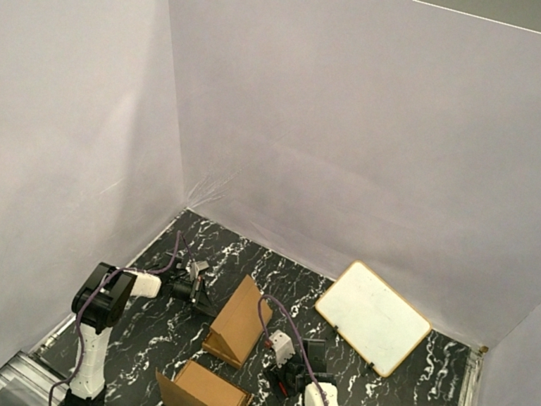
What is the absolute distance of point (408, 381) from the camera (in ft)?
4.013

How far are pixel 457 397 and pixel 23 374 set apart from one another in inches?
48.59

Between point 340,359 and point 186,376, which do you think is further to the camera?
point 340,359

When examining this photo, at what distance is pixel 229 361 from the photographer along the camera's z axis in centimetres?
119.5

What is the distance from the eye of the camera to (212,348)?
3.949 ft

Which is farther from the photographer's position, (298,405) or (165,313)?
(165,313)

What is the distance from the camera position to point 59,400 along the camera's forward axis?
3.618 feet

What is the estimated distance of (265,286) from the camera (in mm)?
1414

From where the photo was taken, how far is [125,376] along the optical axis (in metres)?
1.158

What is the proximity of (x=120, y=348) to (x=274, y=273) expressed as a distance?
1.797 feet

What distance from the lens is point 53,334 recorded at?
1.237 metres

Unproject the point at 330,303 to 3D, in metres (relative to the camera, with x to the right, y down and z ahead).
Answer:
(0.193, 0.324, 1.327)

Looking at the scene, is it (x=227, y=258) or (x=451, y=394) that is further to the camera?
(x=227, y=258)

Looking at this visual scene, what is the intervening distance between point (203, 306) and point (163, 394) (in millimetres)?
269

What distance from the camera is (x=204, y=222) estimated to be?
62.92 inches

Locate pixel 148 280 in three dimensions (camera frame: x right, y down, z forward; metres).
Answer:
(-0.315, 0.203, 1.065)

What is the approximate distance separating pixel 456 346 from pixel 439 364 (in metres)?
0.097
